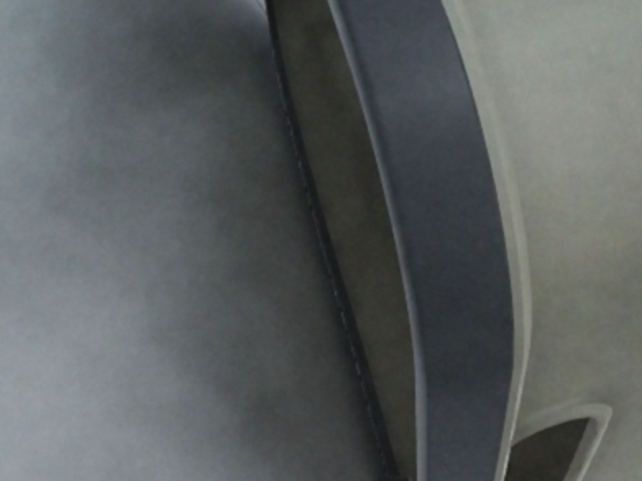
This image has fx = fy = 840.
(1) Camera distance of point column 424, row 394?
Solution: 151 mm
(2) Estimate the camera's range to point column 605, row 473.
Solution: 227 mm
(3) Is point column 0, row 457 or is point column 138, row 7 the farther one from the camera?
Solution: point column 138, row 7
